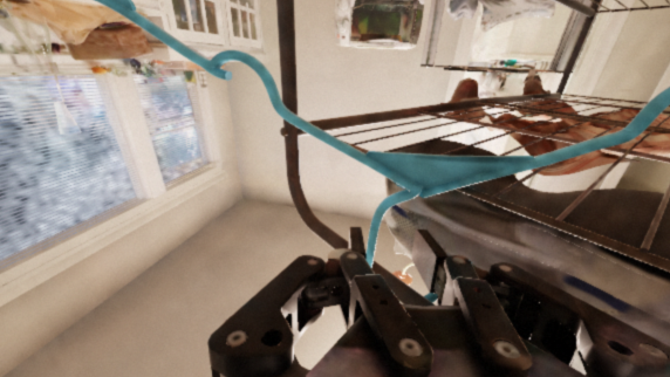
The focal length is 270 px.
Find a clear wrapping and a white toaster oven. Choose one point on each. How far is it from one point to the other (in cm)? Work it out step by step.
Clear wrapping: at (494, 7), depth ≈ 85.5 cm
White toaster oven: at (402, 15), depth ≈ 106.9 cm
Gap in the image plane ≈ 27.2 cm
Depth gap = 106.9 − 85.5 = 21.4 cm
Total distance = √(gap in the image plane² + depth gap²) = √(27.2² + 21.4²) = 34.6 cm
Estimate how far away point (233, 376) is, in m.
0.07
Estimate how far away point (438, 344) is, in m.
0.08
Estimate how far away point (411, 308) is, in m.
0.10
